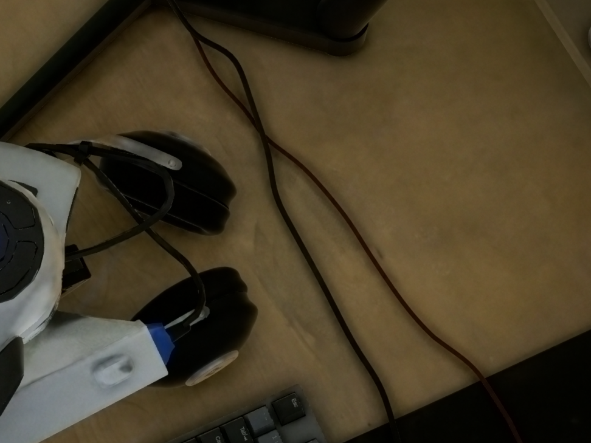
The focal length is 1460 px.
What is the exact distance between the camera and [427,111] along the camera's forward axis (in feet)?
3.985

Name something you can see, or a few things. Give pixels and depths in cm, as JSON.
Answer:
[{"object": "red cable", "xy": [314, 178], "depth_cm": 117.5}, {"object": "black cable", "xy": [293, 231], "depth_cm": 116.4}]

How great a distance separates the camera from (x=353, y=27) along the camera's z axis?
3.858 feet

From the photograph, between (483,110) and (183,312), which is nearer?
(183,312)

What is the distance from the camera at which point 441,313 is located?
115.6cm

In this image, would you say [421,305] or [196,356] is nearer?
[196,356]

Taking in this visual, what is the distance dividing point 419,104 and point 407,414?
0.866 feet

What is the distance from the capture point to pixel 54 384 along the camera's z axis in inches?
35.89

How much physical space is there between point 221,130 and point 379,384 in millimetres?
246

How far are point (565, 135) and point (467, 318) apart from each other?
0.184 m

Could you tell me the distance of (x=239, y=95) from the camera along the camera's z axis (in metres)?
1.206

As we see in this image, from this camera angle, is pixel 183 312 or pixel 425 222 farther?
pixel 425 222

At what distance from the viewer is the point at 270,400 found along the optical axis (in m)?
1.092

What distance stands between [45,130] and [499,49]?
387 millimetres

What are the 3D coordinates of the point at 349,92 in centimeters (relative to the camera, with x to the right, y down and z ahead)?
(4.5, -10.7, 121.5)

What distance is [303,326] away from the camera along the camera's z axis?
1.143 meters

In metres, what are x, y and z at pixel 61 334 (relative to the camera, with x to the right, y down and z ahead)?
(-0.148, 0.071, 0.921)

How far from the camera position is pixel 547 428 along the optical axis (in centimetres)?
112.7
